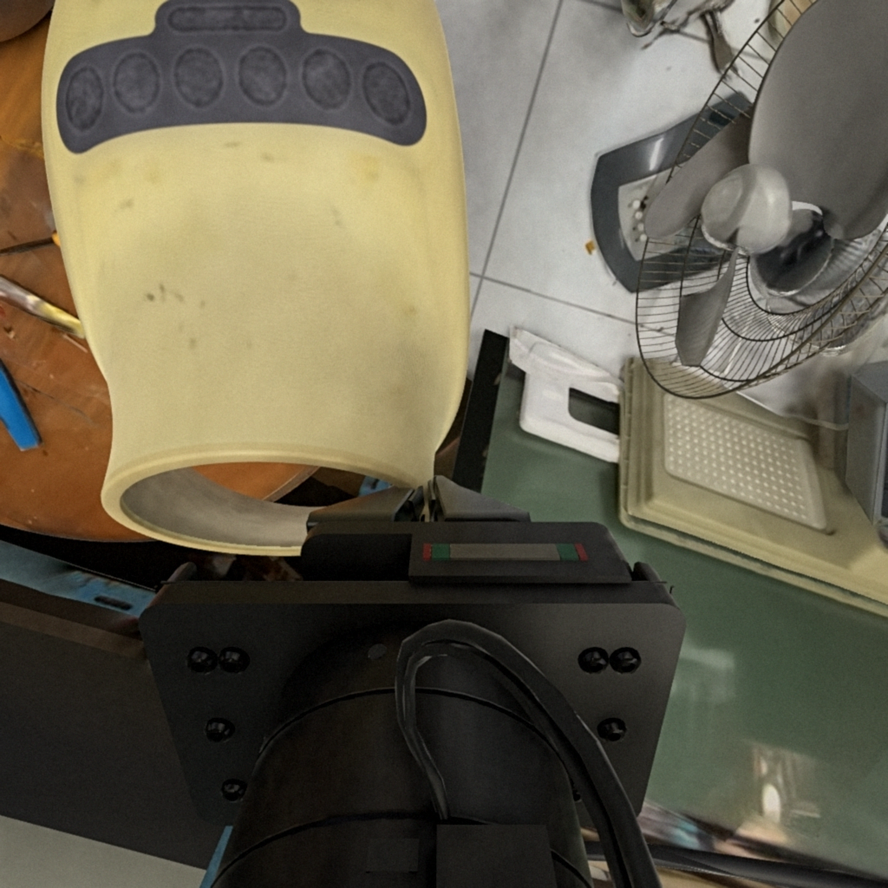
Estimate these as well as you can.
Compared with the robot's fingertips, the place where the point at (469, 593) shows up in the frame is lower.
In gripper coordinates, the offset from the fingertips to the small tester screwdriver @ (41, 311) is 24 cm to the left, 5 cm up and 14 cm forward.
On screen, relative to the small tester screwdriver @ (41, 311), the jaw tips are lower.
